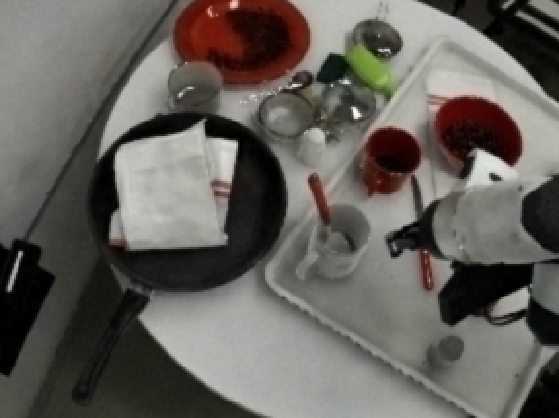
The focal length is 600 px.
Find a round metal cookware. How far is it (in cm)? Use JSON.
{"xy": [380, 45], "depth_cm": 108.8}
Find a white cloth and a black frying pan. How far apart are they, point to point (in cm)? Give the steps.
White cloth: pixel (189, 177), depth ≈ 85.9 cm
Black frying pan: pixel (187, 273), depth ≈ 89.2 cm
Difference across the image ≈ 14.2 cm
Depth difference = 89.2 − 85.9 = 3.3 cm
Distance = √(difference across the image² + depth difference²) = √(14.2² + 3.3²) = 14.6 cm
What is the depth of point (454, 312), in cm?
66.9
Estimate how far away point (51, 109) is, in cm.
97.3
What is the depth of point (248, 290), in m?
0.901
